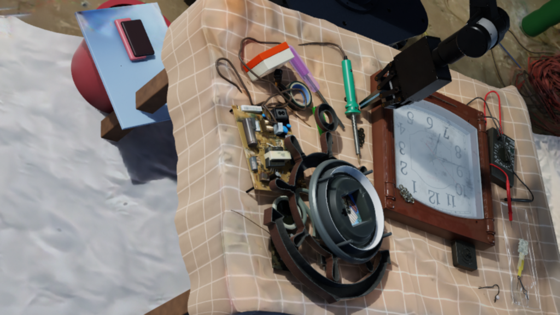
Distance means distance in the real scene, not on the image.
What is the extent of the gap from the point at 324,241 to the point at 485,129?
0.601 metres

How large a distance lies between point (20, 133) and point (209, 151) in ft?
1.856

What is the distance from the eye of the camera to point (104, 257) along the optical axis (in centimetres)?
241.2

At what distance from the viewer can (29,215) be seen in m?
2.342

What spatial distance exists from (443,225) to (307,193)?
1.085 ft

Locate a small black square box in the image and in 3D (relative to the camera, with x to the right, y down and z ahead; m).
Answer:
[459, 258], at (0.362, 0.205, 2.268)

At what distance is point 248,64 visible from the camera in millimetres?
2112

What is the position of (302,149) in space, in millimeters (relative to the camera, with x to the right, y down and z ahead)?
(43, -16, 2137)

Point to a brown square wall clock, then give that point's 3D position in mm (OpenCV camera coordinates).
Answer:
[447,146], at (349, -23, 2346)

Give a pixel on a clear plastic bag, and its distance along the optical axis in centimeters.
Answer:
[525,262], 239.5 centimeters

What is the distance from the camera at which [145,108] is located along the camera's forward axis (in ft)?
7.944

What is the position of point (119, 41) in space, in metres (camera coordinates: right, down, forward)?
(-0.352, -0.255, 2.469)

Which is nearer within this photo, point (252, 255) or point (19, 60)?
point (252, 255)

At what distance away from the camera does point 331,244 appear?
2014mm

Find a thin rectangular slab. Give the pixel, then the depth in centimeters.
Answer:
(139, 41), 248.1 centimeters

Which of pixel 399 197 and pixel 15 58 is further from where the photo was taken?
pixel 15 58

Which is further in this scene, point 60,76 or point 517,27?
point 517,27

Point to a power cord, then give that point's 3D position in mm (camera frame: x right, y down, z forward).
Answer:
[279, 73], at (-2, -159, 2127)

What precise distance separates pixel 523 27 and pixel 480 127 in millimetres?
1463

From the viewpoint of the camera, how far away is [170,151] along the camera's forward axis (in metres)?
2.640

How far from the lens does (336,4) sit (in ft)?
9.207

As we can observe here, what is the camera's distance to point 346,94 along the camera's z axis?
2.253 meters
